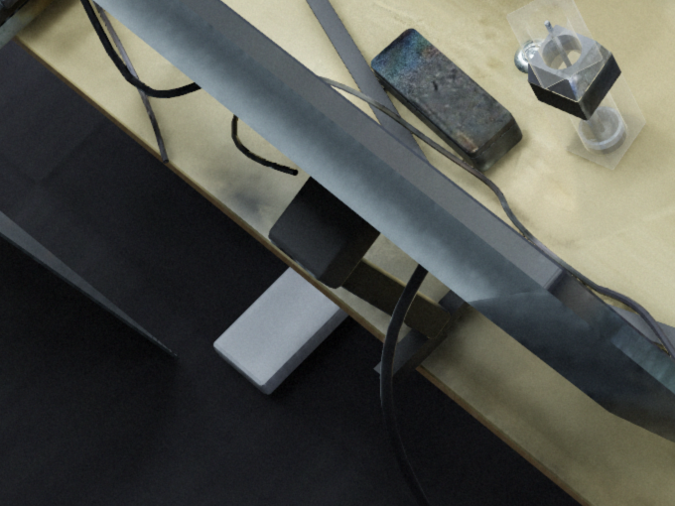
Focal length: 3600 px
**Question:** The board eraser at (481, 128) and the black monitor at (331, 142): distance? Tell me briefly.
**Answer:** Around 0.51 metres.

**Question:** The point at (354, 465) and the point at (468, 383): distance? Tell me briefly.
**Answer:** Around 0.96 metres.

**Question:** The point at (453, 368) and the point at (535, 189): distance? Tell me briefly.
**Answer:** Around 0.15 metres.

